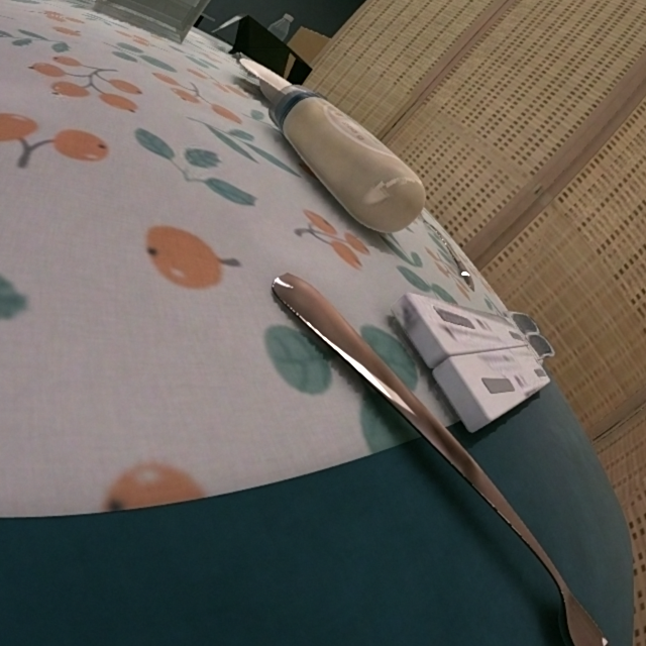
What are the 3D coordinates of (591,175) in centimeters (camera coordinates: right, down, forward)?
(49.4, -26.2, 48.5)

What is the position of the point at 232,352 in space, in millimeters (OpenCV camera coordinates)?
(-21, 7, 80)

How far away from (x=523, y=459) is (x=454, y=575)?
0.354ft

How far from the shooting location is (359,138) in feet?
0.647

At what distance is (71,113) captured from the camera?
96mm

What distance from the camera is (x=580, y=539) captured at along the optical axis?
0.498 feet

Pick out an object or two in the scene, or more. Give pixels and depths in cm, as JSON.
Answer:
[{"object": "cream squeeze bottle", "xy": [379, 195], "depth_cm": 19.3}, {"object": "metal spoon", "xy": [302, 292], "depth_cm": 11.1}, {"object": "black open cardboard box", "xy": [248, 40], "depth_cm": 57.4}]

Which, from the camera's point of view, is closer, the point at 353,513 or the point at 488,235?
the point at 353,513

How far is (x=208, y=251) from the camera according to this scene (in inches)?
3.91

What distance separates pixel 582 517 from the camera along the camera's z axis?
17.6 centimetres

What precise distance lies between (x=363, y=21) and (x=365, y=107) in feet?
1.263

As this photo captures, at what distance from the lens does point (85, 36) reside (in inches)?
6.61

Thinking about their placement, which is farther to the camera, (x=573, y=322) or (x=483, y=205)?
(x=483, y=205)

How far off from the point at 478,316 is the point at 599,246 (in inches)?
19.67

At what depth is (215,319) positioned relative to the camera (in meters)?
0.084

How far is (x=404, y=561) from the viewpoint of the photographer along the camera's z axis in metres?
0.071

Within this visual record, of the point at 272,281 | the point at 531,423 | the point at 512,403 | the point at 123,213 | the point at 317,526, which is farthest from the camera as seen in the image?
the point at 531,423
